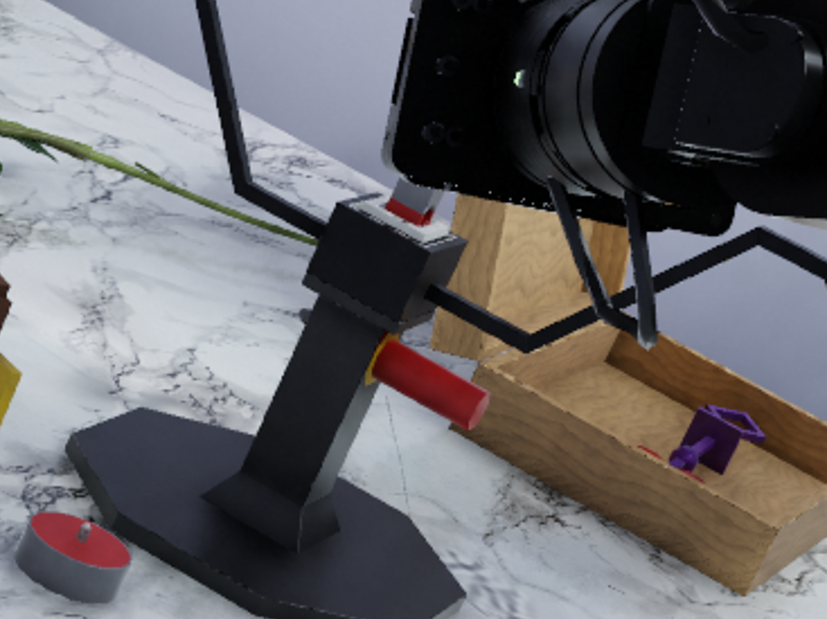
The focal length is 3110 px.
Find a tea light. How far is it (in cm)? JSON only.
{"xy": [73, 557], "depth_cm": 104.4}
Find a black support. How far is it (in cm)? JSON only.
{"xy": [379, 282], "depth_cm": 111.9}
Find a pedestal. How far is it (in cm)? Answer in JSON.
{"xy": [262, 552], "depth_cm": 113.2}
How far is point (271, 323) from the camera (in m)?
1.417
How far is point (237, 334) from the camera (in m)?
1.382
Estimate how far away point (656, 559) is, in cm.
132.9
